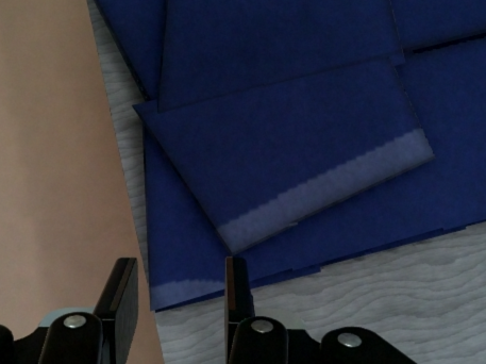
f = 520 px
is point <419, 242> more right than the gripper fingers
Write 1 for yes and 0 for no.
1
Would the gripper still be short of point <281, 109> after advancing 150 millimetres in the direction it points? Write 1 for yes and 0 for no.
0
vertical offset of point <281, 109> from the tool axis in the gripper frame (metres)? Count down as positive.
-0.043
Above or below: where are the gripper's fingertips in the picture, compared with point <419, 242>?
below
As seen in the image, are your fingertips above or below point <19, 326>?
above
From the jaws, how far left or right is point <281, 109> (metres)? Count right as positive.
+0.041
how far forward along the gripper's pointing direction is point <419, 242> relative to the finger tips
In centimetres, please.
8.2
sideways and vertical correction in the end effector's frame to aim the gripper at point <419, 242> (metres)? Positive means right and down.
(+0.107, +0.018)
